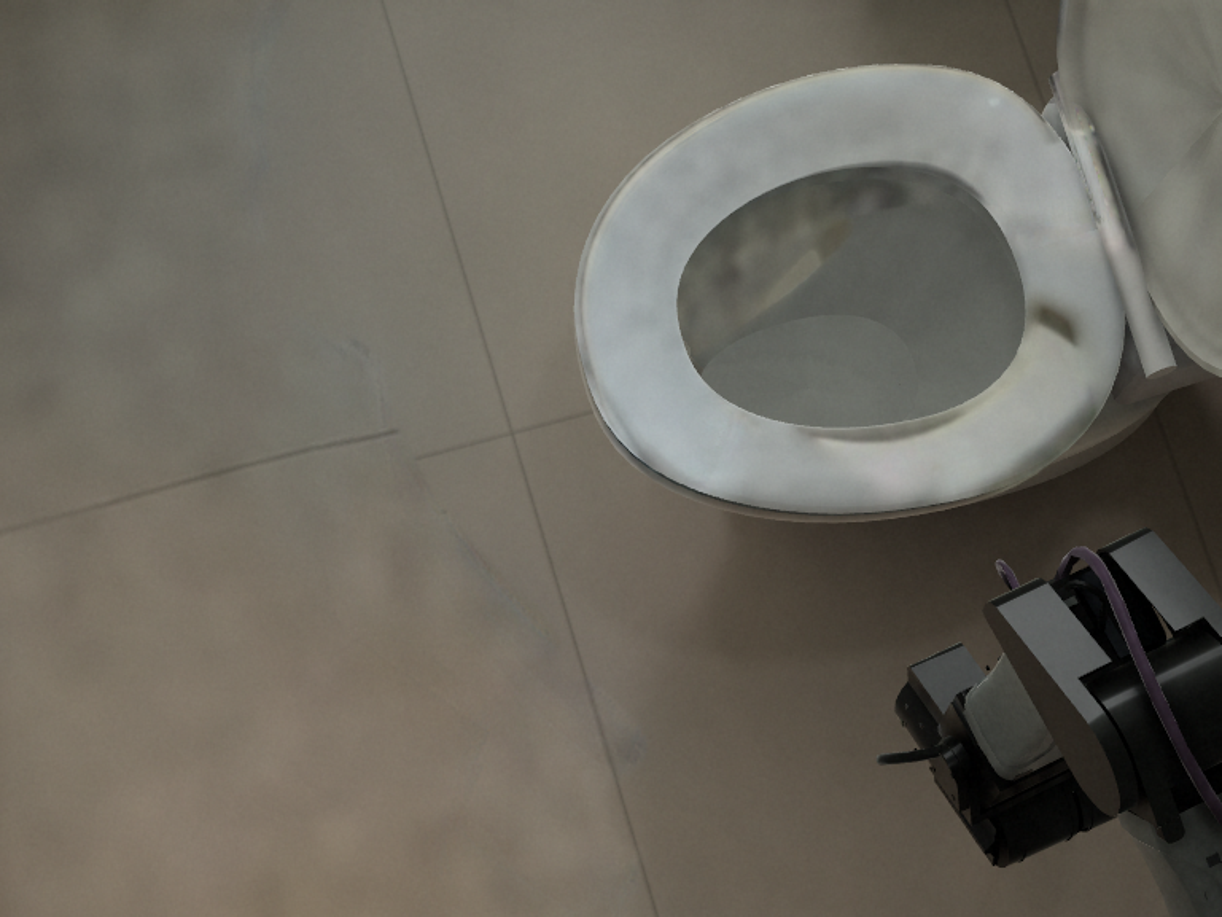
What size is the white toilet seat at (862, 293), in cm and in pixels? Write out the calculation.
Actual size ≈ 43.5 cm
Edge pixels: (585, 373), (1097, 226)
Size in the image = sqrt((1097 - 585)^2 + (373 - 226)^2) = 533 px
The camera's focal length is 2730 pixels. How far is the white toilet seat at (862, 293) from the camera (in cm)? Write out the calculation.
Depth = focal length * actual size / size in the image = 2730 * 43.5 / 533 = 222.8 cm
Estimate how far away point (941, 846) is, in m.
2.478
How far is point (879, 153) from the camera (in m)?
2.209
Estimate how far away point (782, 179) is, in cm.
219.6
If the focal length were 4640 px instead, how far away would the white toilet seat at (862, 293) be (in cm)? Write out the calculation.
Depth = focal length * actual size / size in the image = 4640 * 43.5 / 533 = 378.7 cm
